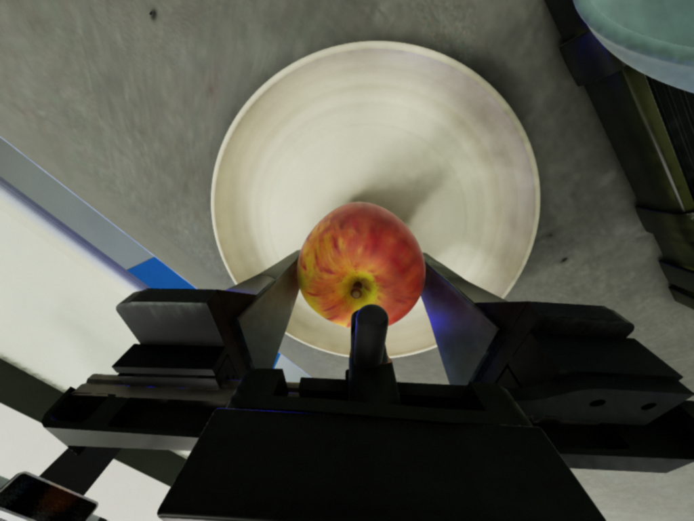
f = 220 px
What's the camera's distance to the point at 622,90?
=> It's 10.3 centimetres away.
does the point at 70,507 sit closer to the lens than the point at 239,206 does
Answer yes or no.
=> no
Depth to the point at 387,431, please.
=> Close to 3.5 centimetres.
i need the depth for the point at 667,169
=> The depth is 11.2 centimetres.
From the camera, how far is the point at 127,182?
=> I'd estimate 17.0 centimetres.
